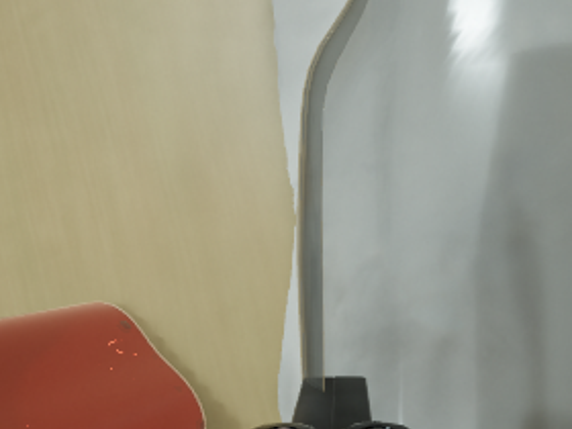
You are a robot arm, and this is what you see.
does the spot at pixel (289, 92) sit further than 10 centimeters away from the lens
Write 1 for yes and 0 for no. 1
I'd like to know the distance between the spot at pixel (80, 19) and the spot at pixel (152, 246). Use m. 0.094
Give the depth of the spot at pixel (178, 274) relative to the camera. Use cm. 24.4
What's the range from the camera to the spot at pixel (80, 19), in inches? 10.4
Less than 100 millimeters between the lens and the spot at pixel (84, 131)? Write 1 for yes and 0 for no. 0
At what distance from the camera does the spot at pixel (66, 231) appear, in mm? 270
